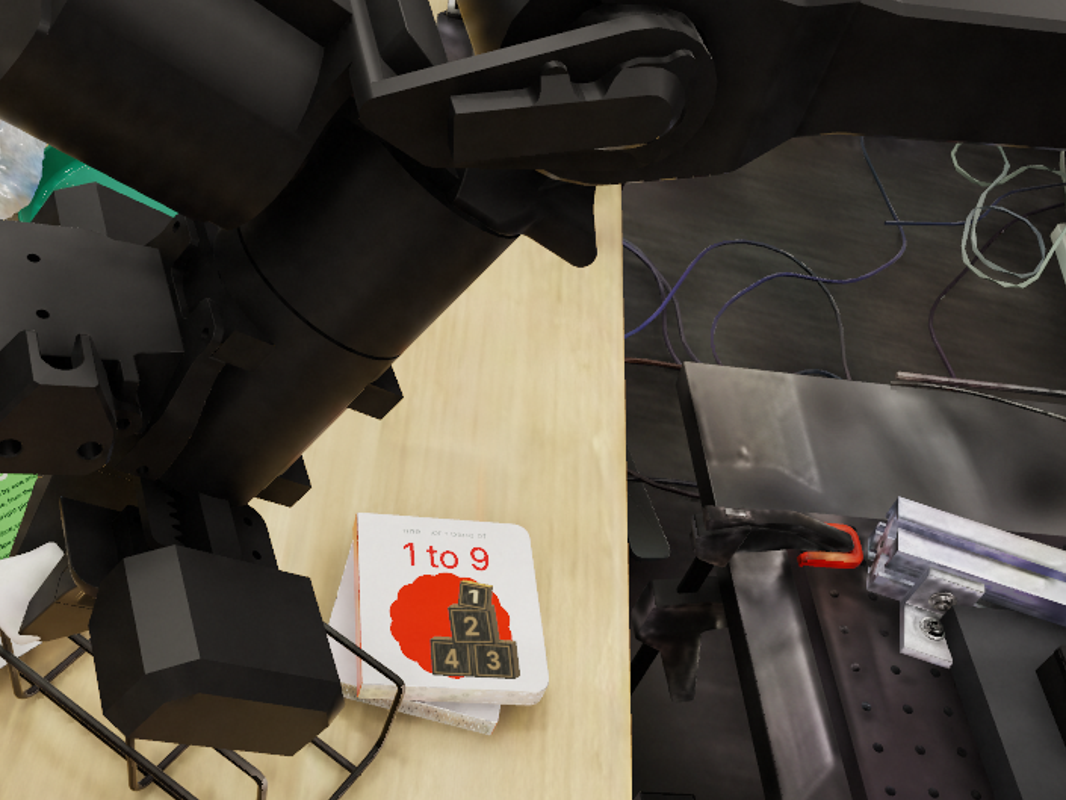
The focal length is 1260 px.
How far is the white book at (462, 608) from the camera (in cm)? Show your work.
True size ~ 9.1 cm
Endpoints: (355, 608), (539, 608)
Apparent size = 539 - 355 = 184 px
Depth = focal length * true size / apparent size = 1260 * 9.1 / 184 = 62.3 cm
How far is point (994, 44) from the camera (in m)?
0.293
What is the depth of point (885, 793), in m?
0.665
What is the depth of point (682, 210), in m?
2.231
